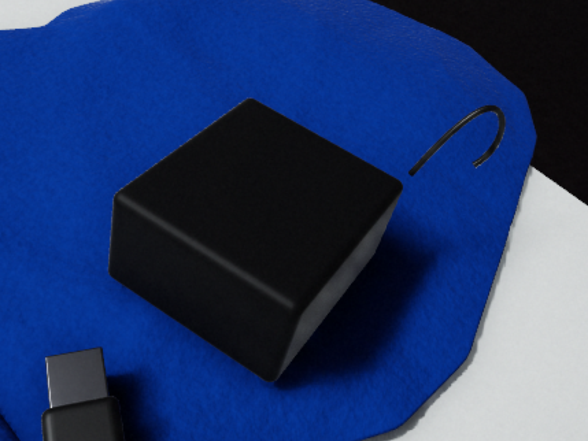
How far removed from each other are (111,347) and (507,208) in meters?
0.14

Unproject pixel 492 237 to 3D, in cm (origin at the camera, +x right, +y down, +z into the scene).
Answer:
(6.5, 0.6, 23.3)

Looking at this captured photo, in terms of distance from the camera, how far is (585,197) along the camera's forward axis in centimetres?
143.5

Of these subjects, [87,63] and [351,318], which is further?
[87,63]

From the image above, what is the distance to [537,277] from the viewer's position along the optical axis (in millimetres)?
231

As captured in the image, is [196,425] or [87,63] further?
[87,63]

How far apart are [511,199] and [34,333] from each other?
0.16 m

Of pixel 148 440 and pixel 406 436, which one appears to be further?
pixel 406 436

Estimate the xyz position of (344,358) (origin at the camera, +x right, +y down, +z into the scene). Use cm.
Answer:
(1.3, 3.6, 18.8)

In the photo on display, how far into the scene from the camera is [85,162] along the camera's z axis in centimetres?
22.2

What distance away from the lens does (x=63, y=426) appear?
0.15 m

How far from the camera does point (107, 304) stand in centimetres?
18.3

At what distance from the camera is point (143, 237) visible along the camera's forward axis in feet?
0.55

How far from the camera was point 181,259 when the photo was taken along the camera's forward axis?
16.3cm

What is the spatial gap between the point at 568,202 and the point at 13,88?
0.654 ft

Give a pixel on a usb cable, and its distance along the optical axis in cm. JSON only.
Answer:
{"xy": [92, 430], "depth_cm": 14.6}

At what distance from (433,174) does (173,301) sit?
10.8cm

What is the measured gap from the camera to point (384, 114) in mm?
257
